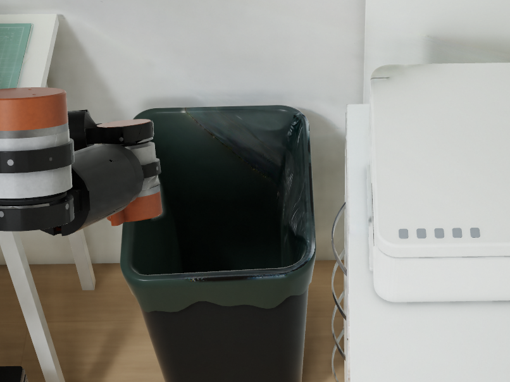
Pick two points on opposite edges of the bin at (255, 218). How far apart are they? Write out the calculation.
Physical size ≈ 36.3 cm
Edge pixels: (120, 265), (314, 260)
Apparent size = √((314 - 120)² + (265 - 260)²) = 194 px
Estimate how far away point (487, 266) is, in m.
1.87
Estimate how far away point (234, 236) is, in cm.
267.0
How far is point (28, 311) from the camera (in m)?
2.30
